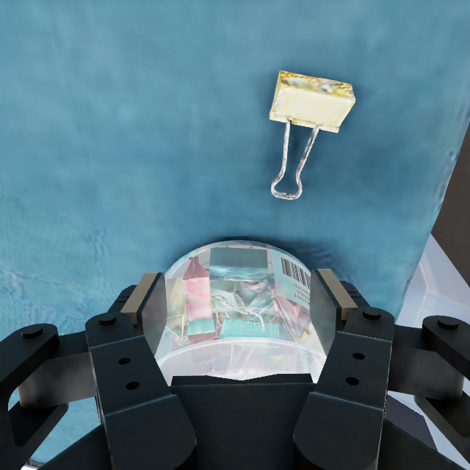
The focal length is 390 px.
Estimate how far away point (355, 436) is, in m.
0.06
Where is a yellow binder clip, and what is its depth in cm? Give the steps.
Pixel: (302, 100)
Endpoints: (290, 199), (319, 77)
Size in pixels = sqrt((319 - 290)^2 + (199 - 77)^2) = 125 px
True size: about 5.7 cm
Depth = focal length * true size / size in pixels = 390 * 5.7 / 125 = 17.8 cm
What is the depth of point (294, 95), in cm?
16.1
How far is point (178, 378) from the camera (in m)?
0.09
